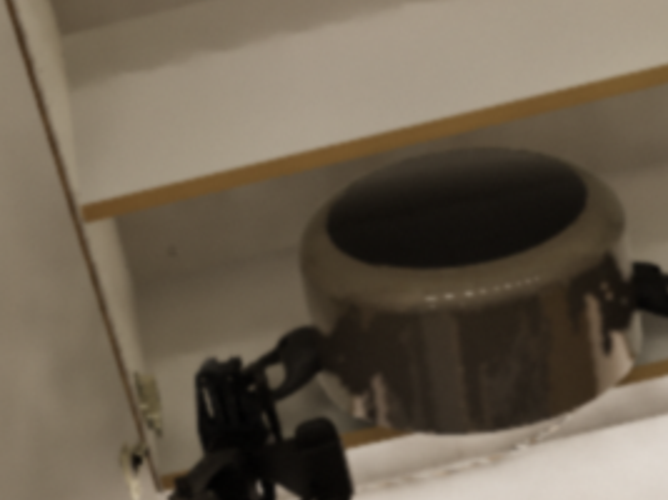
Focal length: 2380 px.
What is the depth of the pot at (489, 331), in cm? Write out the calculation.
Physical size ~ 33.4 cm
Opposite edges: (302, 291), (667, 291)
Apparent size = 667 - 302 = 365 px
Distance from the camera = focal length * physical size / apparent size = 2380 * 33.4 / 365 = 217.8 cm
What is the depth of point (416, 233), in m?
2.104
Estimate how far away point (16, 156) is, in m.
1.905
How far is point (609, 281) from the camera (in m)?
2.057
